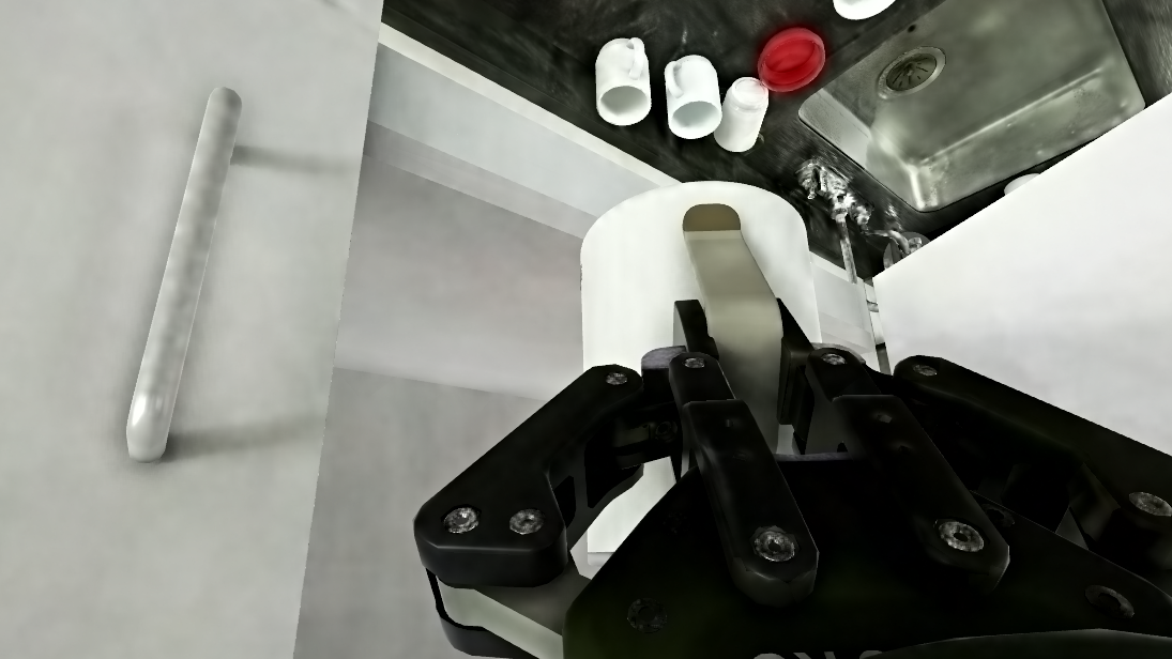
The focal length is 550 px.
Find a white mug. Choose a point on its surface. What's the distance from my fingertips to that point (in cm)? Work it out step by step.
Where the fingertips would meet: pixel (726, 326), depth ≈ 17.1 cm
White mug: pixel (701, 81), depth ≈ 78.6 cm
Forward = object depth - fingertip depth = 78.6 - 17.1 = 61.5 cm
Right of the fingertips ≈ 8.3 cm
Down from the fingertips ≈ -39.4 cm
Distance = sqrt(forward^2 + right^2 + down^2) = sqrt(61.5^2 + 8.3^2 + (-39.4)^2) = 73.5 cm
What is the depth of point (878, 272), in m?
1.330
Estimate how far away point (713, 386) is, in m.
0.116
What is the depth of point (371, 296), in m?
0.360
